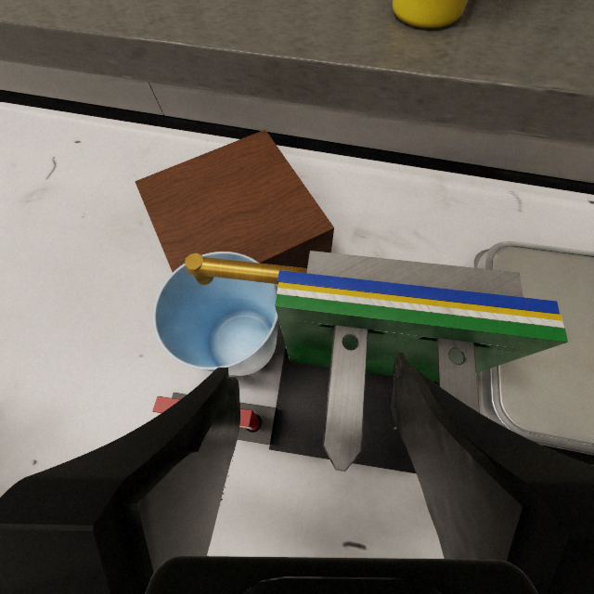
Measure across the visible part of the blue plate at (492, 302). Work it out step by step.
Actual size ≈ 12.0 cm
Edges: (277, 277), (558, 306)
Apparent size = sqrt((558 - 277)^2 + (306 - 277)^2) = 282 px
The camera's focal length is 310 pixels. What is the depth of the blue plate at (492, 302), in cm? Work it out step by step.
Depth = focal length * actual size / apparent size = 310 * 12.0 / 282 = 13.2 cm
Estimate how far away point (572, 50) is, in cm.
24.7
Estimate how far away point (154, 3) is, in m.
0.30
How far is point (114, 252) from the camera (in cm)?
30.0
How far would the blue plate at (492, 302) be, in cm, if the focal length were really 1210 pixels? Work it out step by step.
Depth = focal length * actual size / apparent size = 1210 * 12.0 / 282 = 51.5 cm
